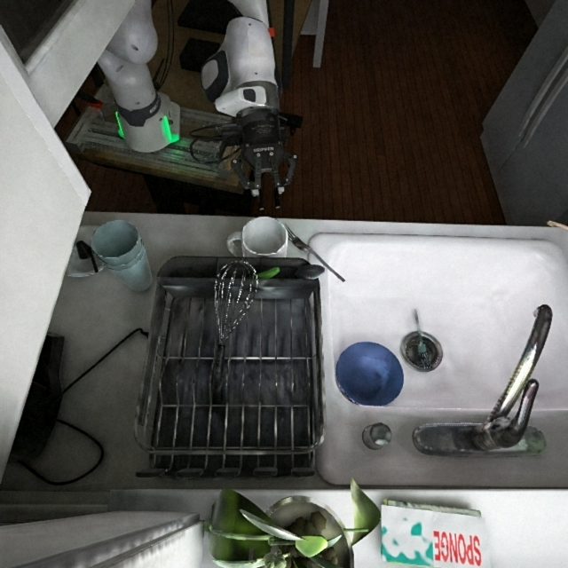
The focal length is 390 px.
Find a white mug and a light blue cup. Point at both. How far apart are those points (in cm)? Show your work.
White mug: at (261, 234), depth ≈ 86.8 cm
Light blue cup: at (117, 235), depth ≈ 79.9 cm
Gap in the image plane ≈ 28.9 cm
Depth gap = 86.8 - 79.9 = 6.9 cm
Straight-line distance = √(gap in the image plane² + depth gap²) = √(28.9² + 6.9²) = 29.7 cm
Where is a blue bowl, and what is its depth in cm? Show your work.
Position in the image: (366, 361)
Edges: (336, 374), (403, 374)
Size in pixels = 403 - 336 = 67 px
Real size ≈ 15.9 cm
Depth = focal length × real size / size in pixels = 390 × 15.9 / 67 = 92.6 cm
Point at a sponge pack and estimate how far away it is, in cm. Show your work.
Position in the image: (443, 532)
Edges: (381, 530), (488, 543)
Size in pixels = √((488 - 381)² + (543 - 530)²) = 108 px
Real size ≈ 11.9 cm
Depth = focal length × real size / size in pixels = 390 × 11.9 / 108 = 43.0 cm
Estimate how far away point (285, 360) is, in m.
0.818
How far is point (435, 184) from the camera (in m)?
2.267
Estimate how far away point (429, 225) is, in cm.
100.8
